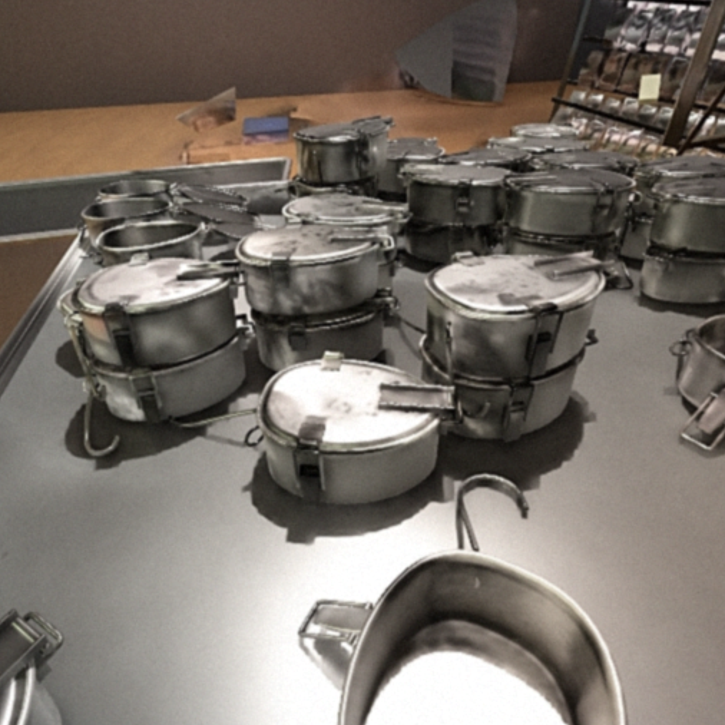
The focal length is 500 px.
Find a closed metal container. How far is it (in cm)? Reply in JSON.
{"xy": [126, 304], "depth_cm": 44.6}
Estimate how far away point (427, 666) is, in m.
0.297
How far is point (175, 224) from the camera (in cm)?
86.1
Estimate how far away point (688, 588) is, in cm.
33.3
